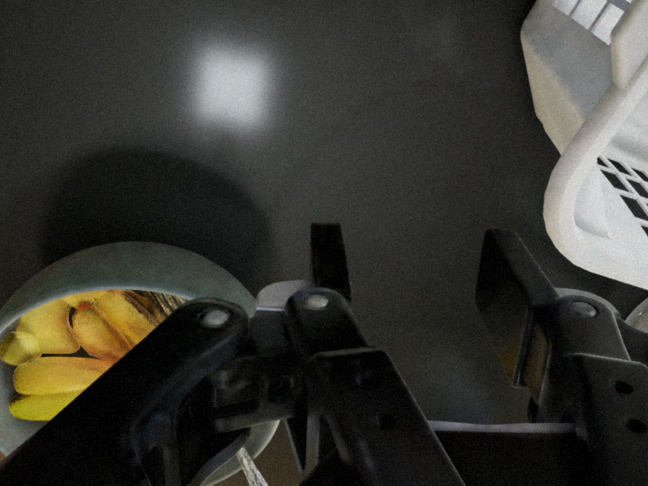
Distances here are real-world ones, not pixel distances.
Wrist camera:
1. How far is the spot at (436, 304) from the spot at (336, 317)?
27.9 cm
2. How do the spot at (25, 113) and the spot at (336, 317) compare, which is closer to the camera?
the spot at (336, 317)
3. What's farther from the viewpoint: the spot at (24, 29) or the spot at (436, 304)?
the spot at (436, 304)
